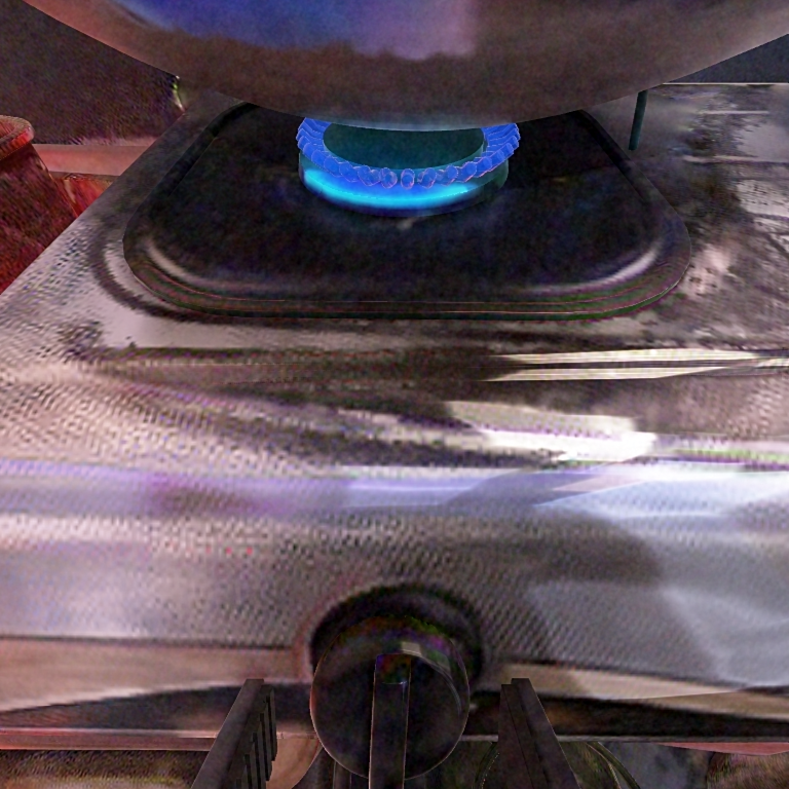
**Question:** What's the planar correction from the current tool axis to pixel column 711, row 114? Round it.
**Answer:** 20cm to the right / 23cm up

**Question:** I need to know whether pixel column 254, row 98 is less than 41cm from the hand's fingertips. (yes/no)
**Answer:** yes

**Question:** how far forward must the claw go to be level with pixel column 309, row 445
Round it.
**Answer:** ~1cm

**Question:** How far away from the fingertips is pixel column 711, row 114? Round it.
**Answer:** ~34cm

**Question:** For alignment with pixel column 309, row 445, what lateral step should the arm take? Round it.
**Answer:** 2cm to the left

